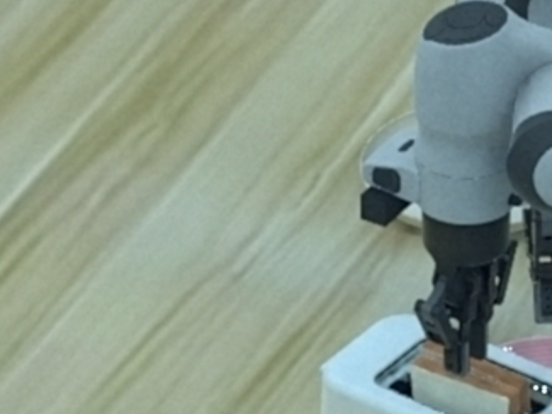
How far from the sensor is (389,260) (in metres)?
4.67

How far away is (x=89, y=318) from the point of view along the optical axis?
15.102ft

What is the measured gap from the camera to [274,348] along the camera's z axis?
455.3 cm

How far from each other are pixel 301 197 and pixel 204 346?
265 millimetres

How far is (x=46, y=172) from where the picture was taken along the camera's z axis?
4814 mm

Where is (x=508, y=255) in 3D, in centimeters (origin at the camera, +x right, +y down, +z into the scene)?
(20.0, 4.2, 416.3)

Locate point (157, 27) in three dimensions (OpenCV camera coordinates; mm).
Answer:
(-123, -186, 5033)

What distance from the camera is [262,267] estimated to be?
4665 mm

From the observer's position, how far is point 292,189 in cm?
477.6

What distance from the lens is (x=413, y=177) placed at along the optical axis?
13.304 feet

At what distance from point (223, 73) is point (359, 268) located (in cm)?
38.1

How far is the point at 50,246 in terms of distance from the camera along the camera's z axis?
470.5 centimetres

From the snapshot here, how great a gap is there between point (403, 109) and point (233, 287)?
350 millimetres

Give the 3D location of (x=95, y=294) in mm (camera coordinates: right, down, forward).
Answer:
(-172, 84, 4636)

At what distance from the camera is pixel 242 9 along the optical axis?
5.06 meters
